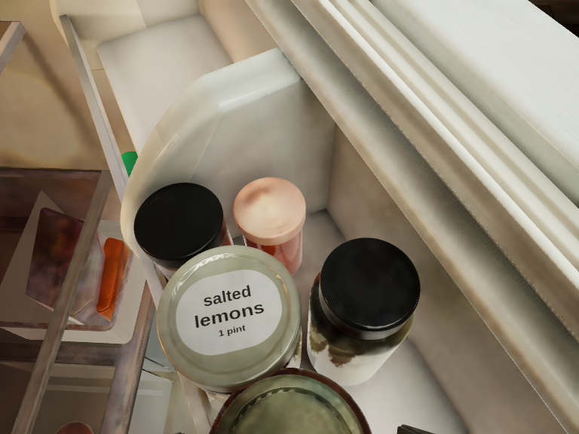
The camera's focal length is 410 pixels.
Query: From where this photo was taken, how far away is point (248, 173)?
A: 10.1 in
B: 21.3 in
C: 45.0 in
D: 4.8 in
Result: A
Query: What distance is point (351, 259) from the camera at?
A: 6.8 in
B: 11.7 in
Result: A
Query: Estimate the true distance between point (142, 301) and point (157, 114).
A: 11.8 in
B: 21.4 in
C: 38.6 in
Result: B
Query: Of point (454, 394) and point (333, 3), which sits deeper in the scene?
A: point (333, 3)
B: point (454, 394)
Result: B
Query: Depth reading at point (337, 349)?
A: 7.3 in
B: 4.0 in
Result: A
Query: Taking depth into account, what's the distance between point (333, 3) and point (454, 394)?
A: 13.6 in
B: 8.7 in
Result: B
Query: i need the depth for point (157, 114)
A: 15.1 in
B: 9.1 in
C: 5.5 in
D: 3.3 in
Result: A
